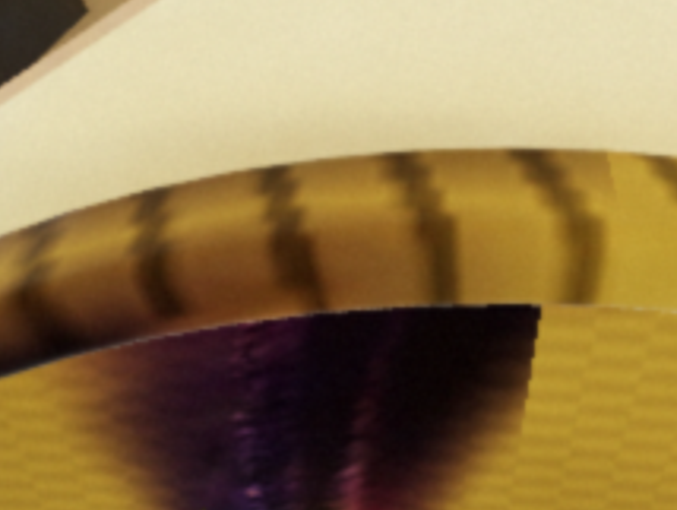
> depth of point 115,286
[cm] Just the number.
12.3
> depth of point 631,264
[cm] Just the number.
11.0
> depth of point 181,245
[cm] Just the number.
12.2
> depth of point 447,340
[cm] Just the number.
19.5
